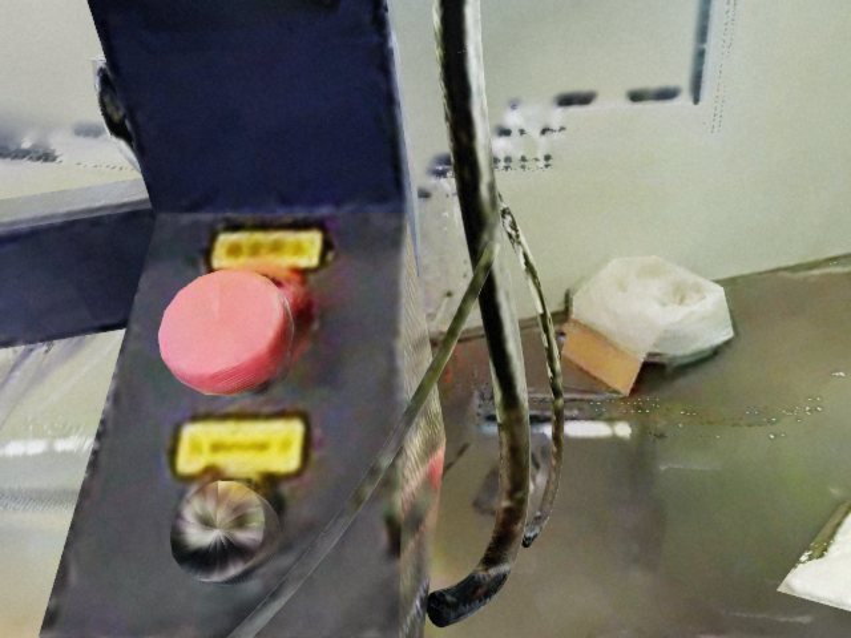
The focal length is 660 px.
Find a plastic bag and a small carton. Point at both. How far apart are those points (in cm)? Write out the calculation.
Plastic bag: pixel (665, 311), depth ≈ 149.6 cm
Small carton: pixel (585, 370), depth ≈ 149.3 cm
Offset in the image plane ≈ 22.4 cm
Depth offset = 149.6 - 149.3 = 0.3 cm
Total distance = √(offset in the image plane² + depth offset²) = √(22.4² + 0.3²) = 22.4 cm
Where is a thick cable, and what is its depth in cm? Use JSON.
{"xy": [484, 206], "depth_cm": 19.5}
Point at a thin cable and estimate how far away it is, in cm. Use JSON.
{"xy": [388, 449], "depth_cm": 17.4}
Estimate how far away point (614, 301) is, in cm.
154.3
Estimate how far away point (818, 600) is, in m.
1.02
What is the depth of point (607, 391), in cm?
149.3
